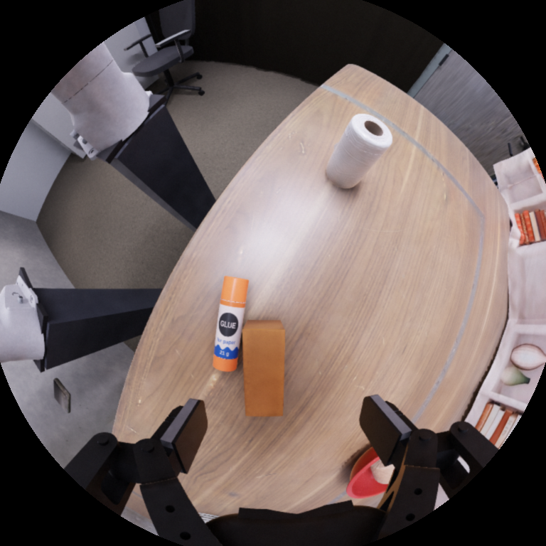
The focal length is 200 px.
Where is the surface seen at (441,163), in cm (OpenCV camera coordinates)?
(35.3, -23.0, 26.0)

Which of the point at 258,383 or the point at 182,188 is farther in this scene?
the point at 182,188

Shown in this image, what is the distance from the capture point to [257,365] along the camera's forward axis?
171 mm

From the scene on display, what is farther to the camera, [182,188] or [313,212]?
[182,188]

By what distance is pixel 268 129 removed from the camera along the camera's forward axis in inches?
45.93

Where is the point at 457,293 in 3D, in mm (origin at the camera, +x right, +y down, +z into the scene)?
(327, 36, 241)

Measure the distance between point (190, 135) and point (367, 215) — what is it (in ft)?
4.951

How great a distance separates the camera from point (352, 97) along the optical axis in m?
0.259

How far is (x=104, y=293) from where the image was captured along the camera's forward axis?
0.490m

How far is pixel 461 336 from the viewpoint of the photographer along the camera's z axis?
0.778 feet

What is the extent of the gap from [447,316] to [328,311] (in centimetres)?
23.0

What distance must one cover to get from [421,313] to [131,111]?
58.1 cm

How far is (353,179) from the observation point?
21.1cm

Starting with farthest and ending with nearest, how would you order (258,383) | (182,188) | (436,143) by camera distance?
1. (182,188)
2. (436,143)
3. (258,383)

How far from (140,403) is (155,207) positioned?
123.1 cm

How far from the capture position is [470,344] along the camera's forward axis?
23.7 cm

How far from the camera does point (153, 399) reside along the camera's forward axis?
0.690 feet

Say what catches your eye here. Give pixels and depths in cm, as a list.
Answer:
- glue stick [231, 342]: 19.7 cm
- orange brown block [265, 348]: 17.2 cm
- white roll [345, 158]: 18.3 cm
